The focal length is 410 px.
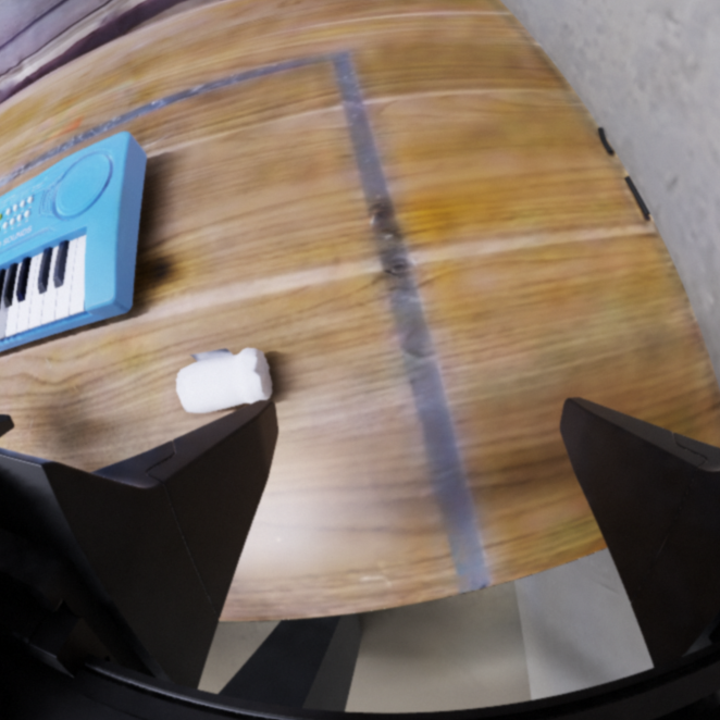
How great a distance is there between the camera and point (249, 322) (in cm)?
27.3

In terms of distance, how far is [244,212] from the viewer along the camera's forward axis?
0.298 m

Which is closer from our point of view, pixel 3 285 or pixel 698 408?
pixel 698 408

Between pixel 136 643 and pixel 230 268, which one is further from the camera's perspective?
pixel 230 268

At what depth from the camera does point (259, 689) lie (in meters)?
0.465

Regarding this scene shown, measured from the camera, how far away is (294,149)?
31.2 centimetres

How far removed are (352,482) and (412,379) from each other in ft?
0.239

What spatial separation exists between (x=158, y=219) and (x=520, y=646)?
125.6 cm

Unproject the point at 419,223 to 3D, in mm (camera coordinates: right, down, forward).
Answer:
(42, -98, 282)

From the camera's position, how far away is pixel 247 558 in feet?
0.760

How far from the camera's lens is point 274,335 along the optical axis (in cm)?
26.9

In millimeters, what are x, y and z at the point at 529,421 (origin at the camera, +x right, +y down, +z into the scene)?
(104, 39, 239)

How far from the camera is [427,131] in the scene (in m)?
0.307

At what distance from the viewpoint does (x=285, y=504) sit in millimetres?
239

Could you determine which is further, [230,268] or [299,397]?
[230,268]

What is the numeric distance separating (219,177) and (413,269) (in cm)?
18.6

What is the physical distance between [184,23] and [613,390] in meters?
0.679
